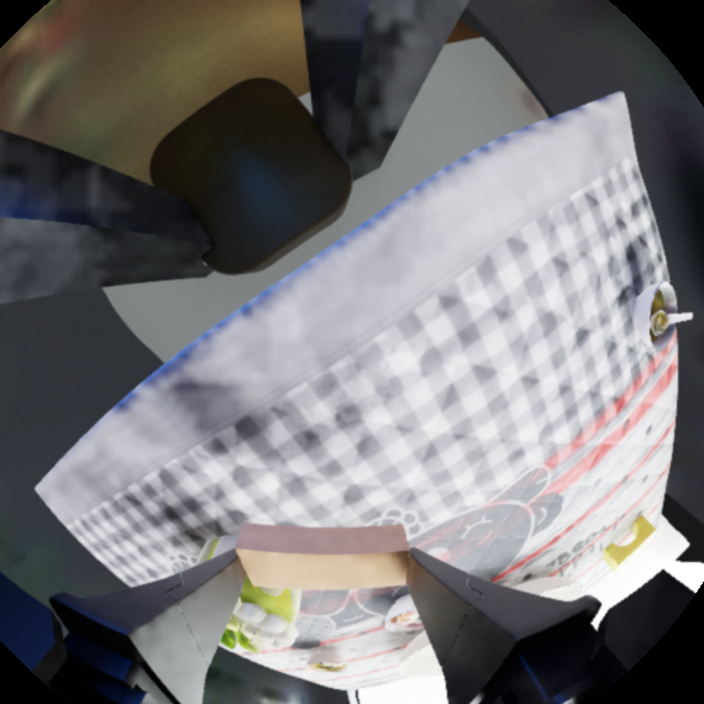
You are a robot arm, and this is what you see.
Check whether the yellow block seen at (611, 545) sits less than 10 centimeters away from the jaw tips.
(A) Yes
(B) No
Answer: (B) No
